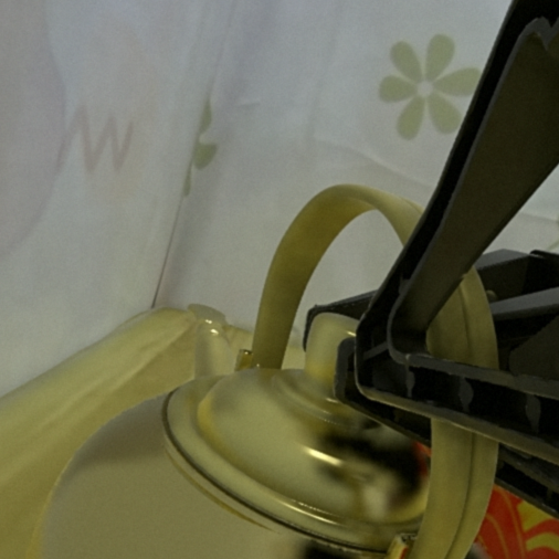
The point at column 539, row 541 has a depth from the camera of 0.25 m.
In the real scene, the point at column 96, row 310 and the point at column 507, row 72 are separated by 0.46 m, point to point.
The point at column 507, row 72 sits 0.07 m from the camera.
The camera is separated from the point at column 23, row 178 by 0.32 m.
